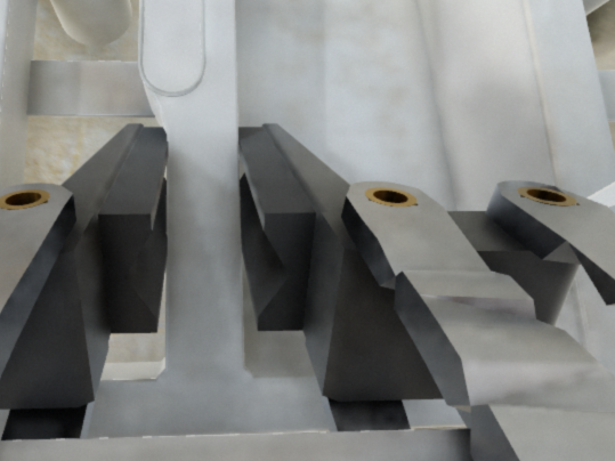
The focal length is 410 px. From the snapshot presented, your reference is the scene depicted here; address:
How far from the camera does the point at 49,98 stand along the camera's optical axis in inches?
3.65

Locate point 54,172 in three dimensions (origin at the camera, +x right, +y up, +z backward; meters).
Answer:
(-0.096, 0.022, -0.131)

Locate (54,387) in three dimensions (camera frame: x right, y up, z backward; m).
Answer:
(-0.034, -0.020, -0.048)

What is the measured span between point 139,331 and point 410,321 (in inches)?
1.76

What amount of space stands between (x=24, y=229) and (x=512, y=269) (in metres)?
0.056

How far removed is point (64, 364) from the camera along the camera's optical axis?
4.7 centimetres

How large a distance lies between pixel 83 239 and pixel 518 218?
0.172 feet

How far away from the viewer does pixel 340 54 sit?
147mm

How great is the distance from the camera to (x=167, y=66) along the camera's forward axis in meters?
0.088

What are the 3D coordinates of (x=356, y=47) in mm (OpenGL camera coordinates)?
(14, 68, -150)

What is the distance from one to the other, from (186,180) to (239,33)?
0.256ft

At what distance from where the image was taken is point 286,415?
0.293 feet

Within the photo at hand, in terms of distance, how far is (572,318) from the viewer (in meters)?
0.115

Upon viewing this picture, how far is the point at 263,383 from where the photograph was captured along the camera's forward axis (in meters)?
0.088

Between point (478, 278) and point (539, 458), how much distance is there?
16mm

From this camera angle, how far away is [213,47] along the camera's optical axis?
0.092m

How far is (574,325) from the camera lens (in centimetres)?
11.4
